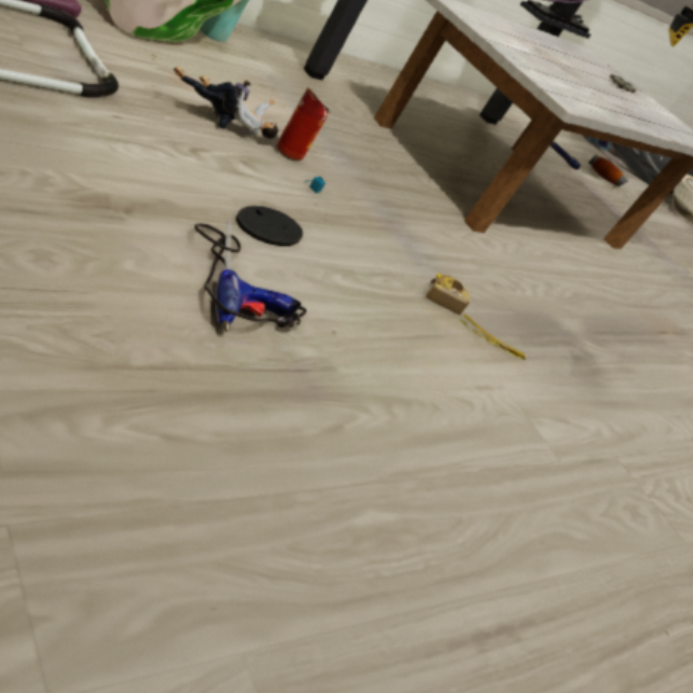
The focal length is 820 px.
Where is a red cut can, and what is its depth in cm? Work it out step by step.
Pixel: (311, 123)
Edge pixels: (285, 157), (318, 100)
Size in pixels = √((318 − 285)² + (157 − 100)²) = 66 px
Actual size ≈ 12.3 cm
Depth = focal length × actual size / size in pixels = 820 × 12.3 / 66 = 152.8 cm
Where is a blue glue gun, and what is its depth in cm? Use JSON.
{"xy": [270, 301], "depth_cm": 109.3}
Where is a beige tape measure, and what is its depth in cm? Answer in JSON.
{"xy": [450, 292], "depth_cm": 132.3}
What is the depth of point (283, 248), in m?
1.25
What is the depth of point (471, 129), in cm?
213.8
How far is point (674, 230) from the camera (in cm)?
226.2
